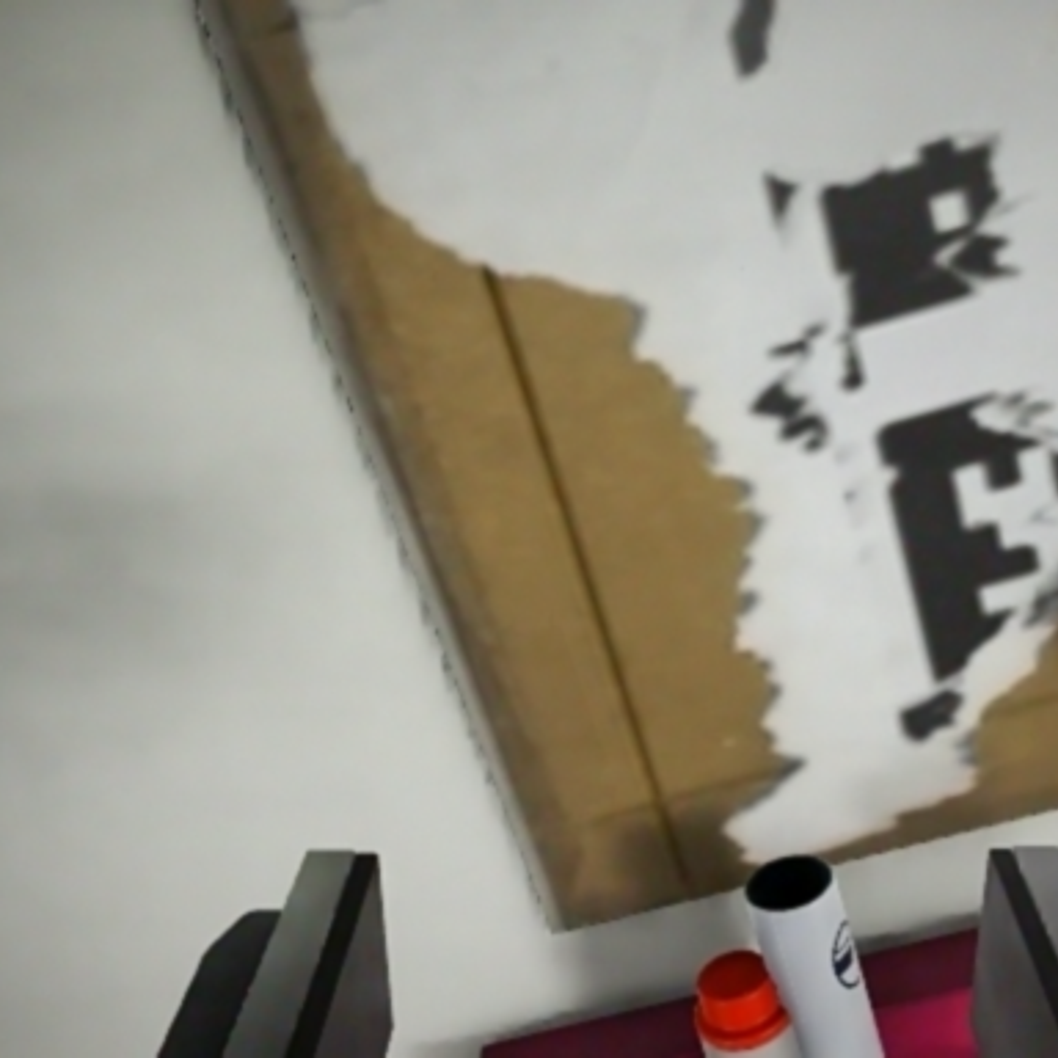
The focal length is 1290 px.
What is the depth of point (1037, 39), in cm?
21.5
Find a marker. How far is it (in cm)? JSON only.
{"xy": [841, 1018], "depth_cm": 23.8}
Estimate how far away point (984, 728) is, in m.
0.256
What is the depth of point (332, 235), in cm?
22.3
